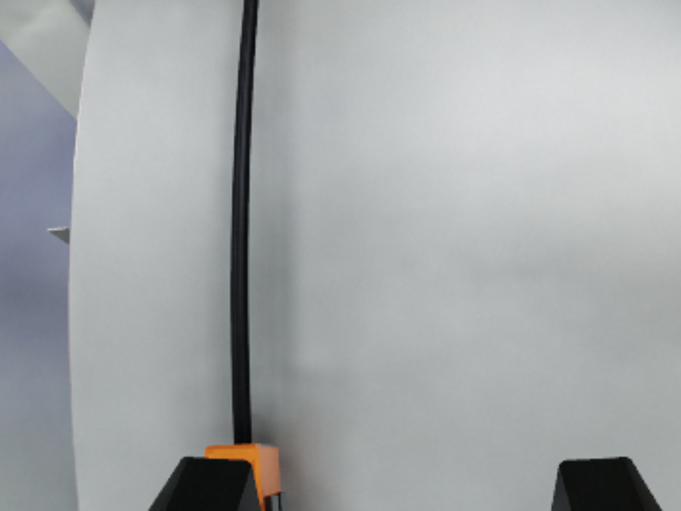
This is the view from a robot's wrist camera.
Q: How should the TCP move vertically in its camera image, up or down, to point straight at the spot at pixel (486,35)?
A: up
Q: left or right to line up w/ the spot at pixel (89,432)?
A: left
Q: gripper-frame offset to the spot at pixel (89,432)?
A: left 96 millimetres, down 37 millimetres and forward 65 millimetres
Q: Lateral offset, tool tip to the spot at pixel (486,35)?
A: right 25 millimetres
